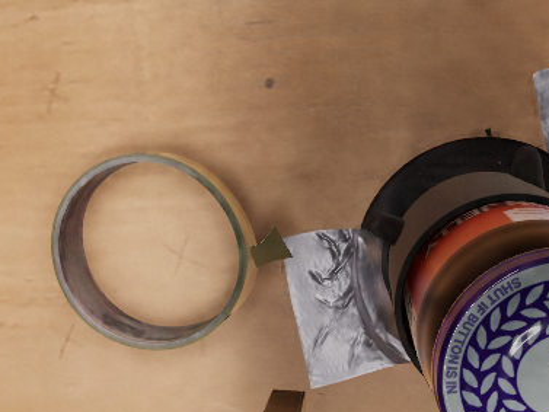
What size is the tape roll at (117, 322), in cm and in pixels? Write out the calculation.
Physical size ≈ 8.2 cm
Opposite edges: (83, 173), (224, 321)
Apparent size = √((224 − 83)² + (321 − 173)²) = 204 px
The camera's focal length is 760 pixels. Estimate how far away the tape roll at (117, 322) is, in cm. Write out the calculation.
Depth = focal length × physical size ÷ apparent size = 760 × 8.2 ÷ 204 = 30.5 cm
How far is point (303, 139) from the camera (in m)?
0.318
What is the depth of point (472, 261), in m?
0.214
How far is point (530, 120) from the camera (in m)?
0.311
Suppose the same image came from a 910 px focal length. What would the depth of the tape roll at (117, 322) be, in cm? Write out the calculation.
Depth = focal length × physical size ÷ apparent size = 910 × 8.2 ÷ 204 = 36.6 cm
